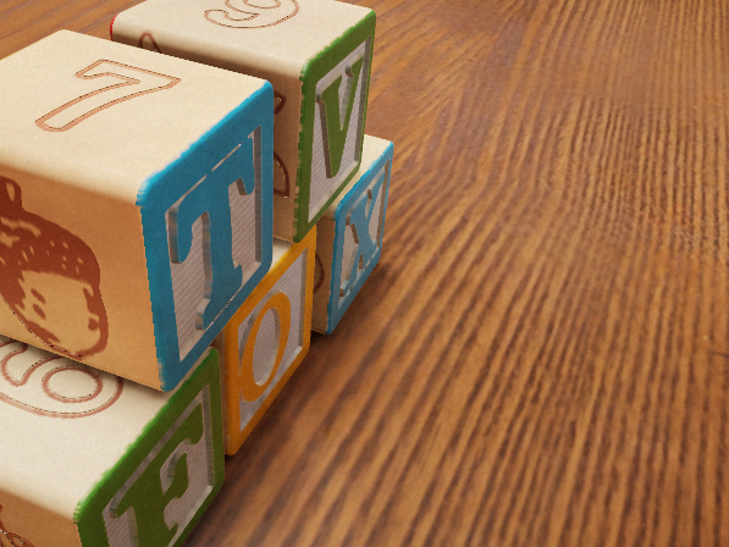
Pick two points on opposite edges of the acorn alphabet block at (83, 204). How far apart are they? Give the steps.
Actual size ≈ 3.9 cm
Edges: (47, 350), (124, 44)
Size in pixels = √((124 − 47)² + (350 − 44)²) = 316 px
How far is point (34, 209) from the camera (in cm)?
7.9
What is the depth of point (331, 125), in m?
0.115
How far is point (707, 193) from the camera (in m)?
0.208
